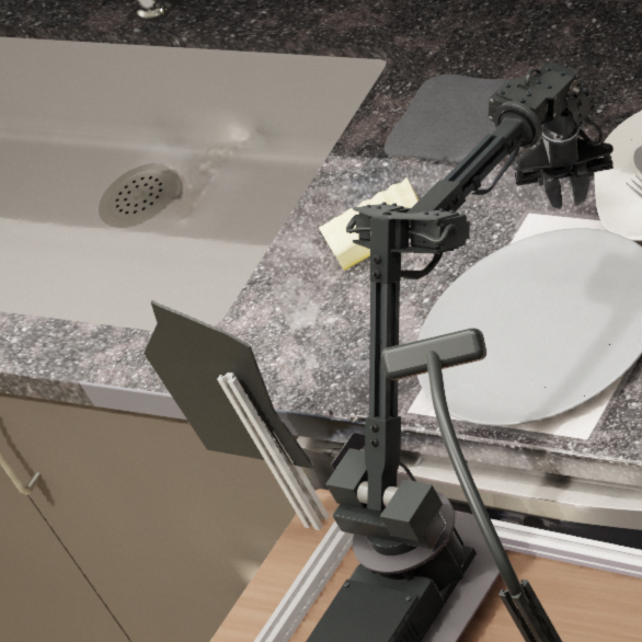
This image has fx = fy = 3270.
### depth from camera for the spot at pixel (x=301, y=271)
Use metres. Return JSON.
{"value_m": 3.52}

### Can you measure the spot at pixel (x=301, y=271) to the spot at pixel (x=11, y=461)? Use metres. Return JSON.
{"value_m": 0.50}

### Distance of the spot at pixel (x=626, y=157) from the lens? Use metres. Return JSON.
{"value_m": 3.42}

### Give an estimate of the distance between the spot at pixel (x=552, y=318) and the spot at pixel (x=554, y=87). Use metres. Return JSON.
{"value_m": 0.25}

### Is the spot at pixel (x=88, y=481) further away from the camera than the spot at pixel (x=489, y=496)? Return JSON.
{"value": true}

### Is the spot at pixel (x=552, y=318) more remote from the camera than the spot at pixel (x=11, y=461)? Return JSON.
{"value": false}

